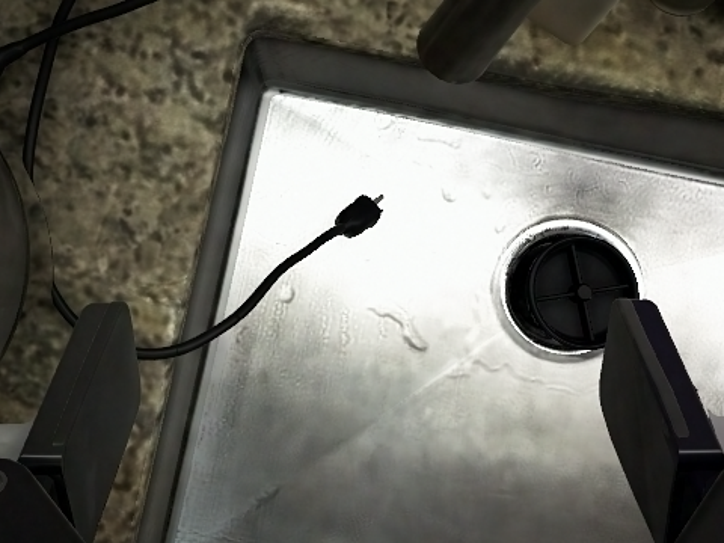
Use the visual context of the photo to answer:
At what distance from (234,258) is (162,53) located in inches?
7.56

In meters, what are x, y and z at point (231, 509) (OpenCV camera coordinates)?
(-0.098, 0.178, 0.733)

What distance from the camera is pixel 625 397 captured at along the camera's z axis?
15.6 cm

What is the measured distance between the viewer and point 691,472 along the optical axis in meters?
0.132

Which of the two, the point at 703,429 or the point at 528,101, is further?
the point at 528,101

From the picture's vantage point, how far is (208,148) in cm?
59.4

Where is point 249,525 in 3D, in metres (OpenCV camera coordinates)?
(-0.084, 0.190, 0.733)

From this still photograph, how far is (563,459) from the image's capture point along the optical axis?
74.8cm

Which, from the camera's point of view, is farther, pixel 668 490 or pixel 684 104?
pixel 684 104

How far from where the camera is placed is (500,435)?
748 millimetres

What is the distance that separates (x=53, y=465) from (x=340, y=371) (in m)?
0.617

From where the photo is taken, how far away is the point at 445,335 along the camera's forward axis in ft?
2.464

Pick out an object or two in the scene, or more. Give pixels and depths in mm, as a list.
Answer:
- black sink stopper [595, 273]: 743 mm

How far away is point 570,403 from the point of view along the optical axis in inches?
29.60

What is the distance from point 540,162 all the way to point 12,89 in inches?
15.18

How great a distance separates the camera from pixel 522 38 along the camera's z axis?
1.978ft

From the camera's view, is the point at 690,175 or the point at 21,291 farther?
the point at 690,175

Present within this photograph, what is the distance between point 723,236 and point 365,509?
0.343m
